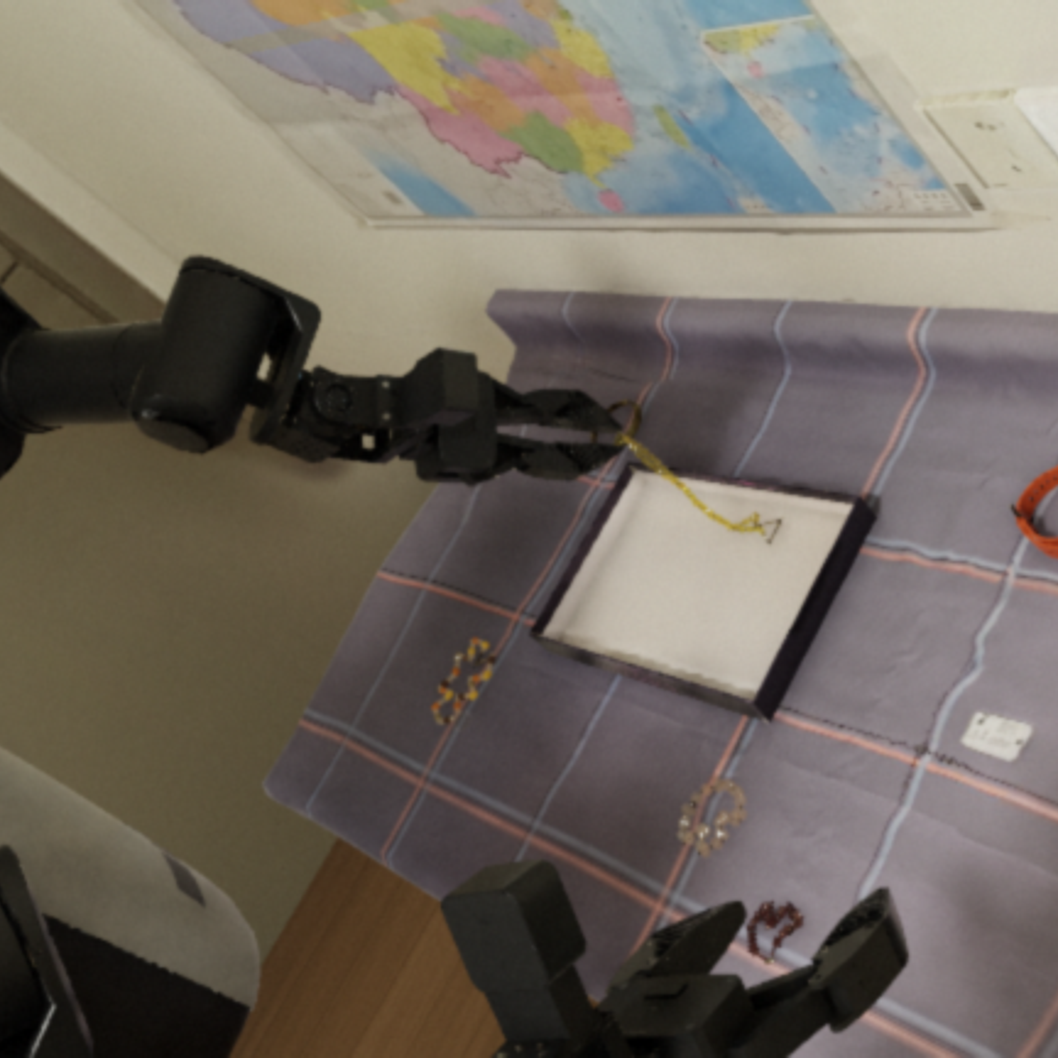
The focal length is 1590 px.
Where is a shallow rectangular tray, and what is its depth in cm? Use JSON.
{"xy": [633, 618], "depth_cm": 142.5}
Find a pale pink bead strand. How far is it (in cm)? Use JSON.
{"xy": [699, 831], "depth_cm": 122.0}
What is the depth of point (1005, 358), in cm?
126.2
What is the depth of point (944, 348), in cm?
130.8
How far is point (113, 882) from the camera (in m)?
0.942
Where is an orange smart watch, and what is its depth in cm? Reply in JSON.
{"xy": [1056, 478], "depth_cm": 118.1}
